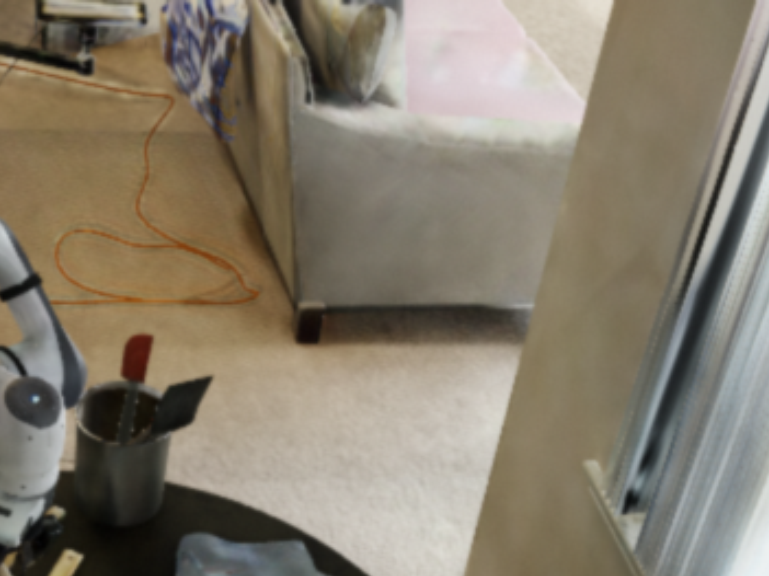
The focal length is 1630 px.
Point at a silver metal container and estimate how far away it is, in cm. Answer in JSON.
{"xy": [119, 498], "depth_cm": 230.0}
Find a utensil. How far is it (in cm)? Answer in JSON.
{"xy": [139, 351], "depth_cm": 232.2}
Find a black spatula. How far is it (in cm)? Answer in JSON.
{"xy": [176, 404], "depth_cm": 217.6}
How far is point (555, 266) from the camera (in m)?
2.551
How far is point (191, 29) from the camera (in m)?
3.715
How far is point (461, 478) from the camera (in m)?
3.737
